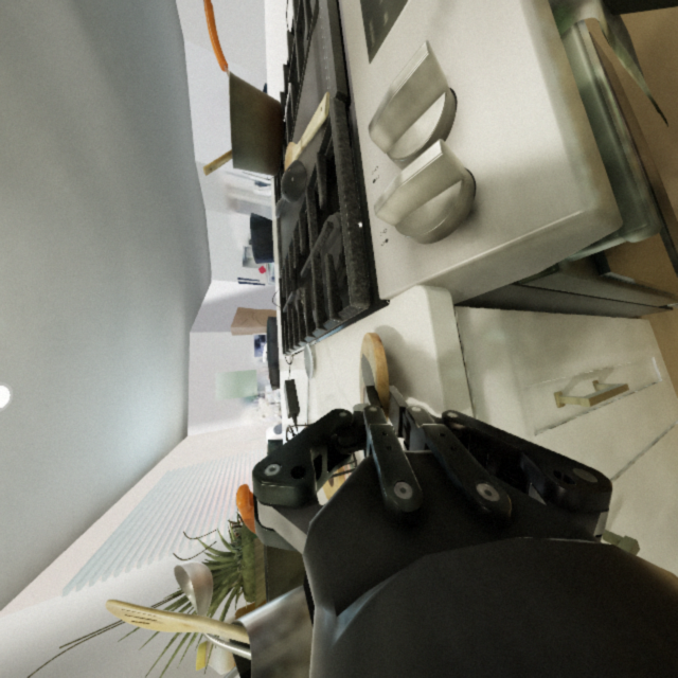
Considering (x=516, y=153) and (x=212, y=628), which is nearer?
(x=516, y=153)

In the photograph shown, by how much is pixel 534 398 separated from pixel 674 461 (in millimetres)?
439

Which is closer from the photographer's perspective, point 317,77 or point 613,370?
point 317,77

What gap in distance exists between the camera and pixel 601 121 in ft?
0.541

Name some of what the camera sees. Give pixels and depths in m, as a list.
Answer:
- black stove grate [357,281]: 0.205 m
- wooden utensil [116,608]: 0.210 m
- potted plant [248,548]: 0.543 m
- range knob [417,201]: 0.141 m

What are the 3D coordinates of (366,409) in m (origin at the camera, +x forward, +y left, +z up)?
(0.117, -0.016, -0.041)

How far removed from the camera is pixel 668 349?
543 mm

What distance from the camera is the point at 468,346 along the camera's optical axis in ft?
0.653

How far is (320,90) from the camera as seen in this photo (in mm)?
306

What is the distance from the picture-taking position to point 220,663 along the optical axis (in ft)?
1.593

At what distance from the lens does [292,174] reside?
1.254 ft

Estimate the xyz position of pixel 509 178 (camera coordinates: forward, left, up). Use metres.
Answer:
(0.121, -0.104, 0.098)

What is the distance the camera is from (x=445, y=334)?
0.526ft

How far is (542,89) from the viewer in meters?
0.110

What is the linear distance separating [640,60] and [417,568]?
1.313m

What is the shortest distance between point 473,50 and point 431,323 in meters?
0.190

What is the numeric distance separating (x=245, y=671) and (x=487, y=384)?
0.456 m

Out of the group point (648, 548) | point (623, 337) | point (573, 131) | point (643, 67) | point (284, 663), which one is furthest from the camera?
point (643, 67)
